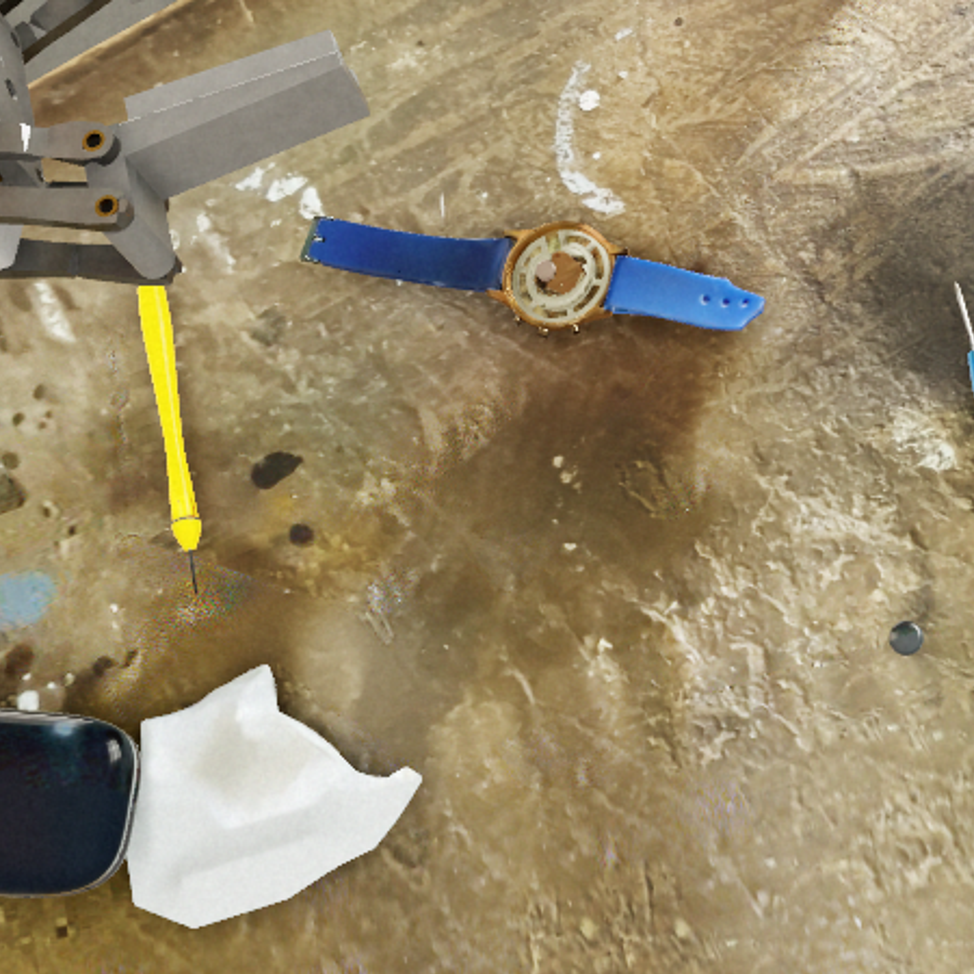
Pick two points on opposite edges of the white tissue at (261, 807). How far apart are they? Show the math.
Actual size: about 7.3 cm
Edge pixels: (209, 695), (300, 889)
Size in pixels = sqrt((300 - 209)^2 + (889 - 695)^2) = 214 px
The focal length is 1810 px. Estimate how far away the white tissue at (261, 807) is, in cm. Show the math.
Depth = focal length * actual size / size in pixels = 1810 * 7.3 / 214 = 61.7 cm
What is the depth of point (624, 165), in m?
0.624
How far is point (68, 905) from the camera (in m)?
0.591
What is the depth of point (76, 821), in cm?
56.8
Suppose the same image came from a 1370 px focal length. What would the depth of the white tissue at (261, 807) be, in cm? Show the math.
Depth = focal length * actual size / size in pixels = 1370 * 7.3 / 214 = 46.7 cm
